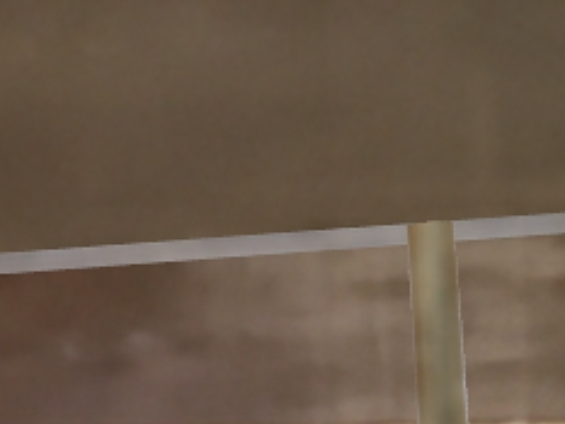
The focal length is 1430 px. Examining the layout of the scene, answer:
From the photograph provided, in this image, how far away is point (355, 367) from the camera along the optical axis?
17.83 inches

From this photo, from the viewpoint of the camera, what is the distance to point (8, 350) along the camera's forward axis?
44.6 cm

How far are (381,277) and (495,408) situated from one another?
0.176 ft

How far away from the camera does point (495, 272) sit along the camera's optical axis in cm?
45.6

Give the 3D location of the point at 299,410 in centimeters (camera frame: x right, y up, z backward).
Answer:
(0.5, -6.2, -45.1)

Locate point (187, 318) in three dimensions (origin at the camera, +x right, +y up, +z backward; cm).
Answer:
(-3.0, -3.4, -44.9)

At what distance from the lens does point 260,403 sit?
451 millimetres

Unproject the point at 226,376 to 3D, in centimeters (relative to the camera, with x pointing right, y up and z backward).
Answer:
(-1.8, -5.2, -45.1)

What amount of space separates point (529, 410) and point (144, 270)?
127 mm

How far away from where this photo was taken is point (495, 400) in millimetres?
455

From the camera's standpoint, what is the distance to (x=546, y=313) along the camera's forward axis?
45.6 centimetres

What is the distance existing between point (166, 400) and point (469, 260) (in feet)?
0.343

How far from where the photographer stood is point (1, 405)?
0.446 m

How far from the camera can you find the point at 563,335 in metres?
0.457

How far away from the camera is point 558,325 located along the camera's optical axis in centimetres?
45.6
